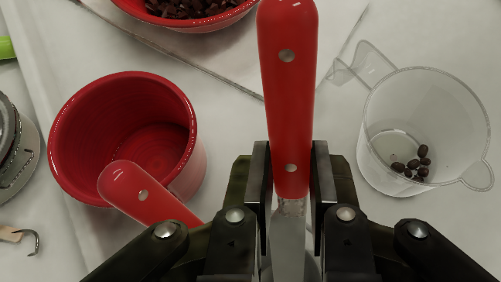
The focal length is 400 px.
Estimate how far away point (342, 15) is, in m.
0.391
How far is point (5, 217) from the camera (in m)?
0.314
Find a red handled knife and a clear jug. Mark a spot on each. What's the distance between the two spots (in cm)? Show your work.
Red handled knife: pixel (292, 24), depth: about 10.6 cm
Clear jug: pixel (434, 119), depth: about 31.5 cm
Offset in the image plane: about 11.6 cm
Depth offset = 31.5 - 10.6 = 20.9 cm
Straight-line distance = sqrt(offset in the image plane^2 + depth offset^2) = sqrt(11.6^2 + 20.9^2) = 23.9 cm
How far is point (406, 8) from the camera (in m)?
0.402
